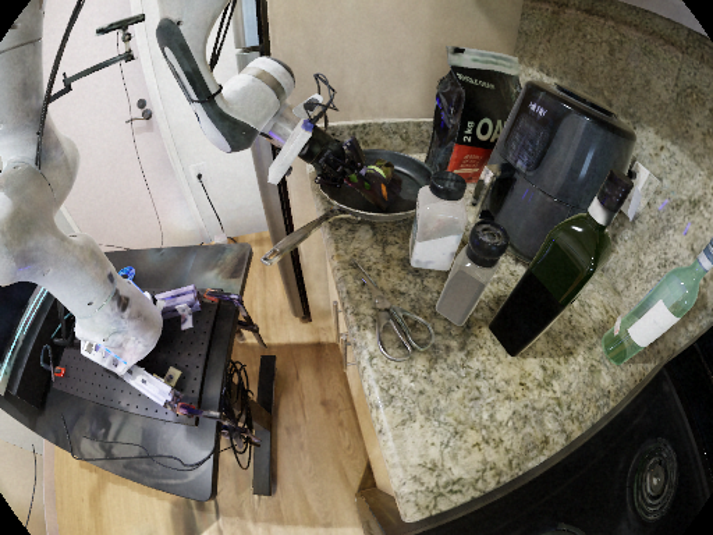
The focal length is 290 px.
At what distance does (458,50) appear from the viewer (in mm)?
483

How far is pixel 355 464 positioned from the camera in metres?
1.022

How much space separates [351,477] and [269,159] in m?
1.213

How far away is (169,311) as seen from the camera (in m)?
0.537

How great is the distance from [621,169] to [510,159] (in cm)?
21.6

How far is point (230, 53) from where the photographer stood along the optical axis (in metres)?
1.024

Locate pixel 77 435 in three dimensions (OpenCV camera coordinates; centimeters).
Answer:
(-60.3, 36.2, 33.9)

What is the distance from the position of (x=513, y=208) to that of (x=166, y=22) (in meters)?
0.601

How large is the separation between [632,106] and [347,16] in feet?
2.126

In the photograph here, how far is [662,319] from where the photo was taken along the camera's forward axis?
0.262m

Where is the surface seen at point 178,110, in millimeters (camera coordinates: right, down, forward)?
(-913, -806, 1147)

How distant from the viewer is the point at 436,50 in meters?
0.582

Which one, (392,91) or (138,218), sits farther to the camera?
(138,218)

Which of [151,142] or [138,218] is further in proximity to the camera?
[138,218]

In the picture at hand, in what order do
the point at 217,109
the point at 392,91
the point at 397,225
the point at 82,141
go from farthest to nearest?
the point at 82,141, the point at 392,91, the point at 397,225, the point at 217,109

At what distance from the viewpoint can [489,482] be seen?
278 mm

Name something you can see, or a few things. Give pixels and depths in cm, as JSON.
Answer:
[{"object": "pepper shaker bottle", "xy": [467, 289], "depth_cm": 37.5}, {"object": "light green bottle", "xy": [621, 342], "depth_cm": 34.4}, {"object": "white container", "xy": [443, 192], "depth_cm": 39.8}, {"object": "dark green bottle", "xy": [574, 259], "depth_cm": 25.1}]

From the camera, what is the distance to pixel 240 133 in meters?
0.373
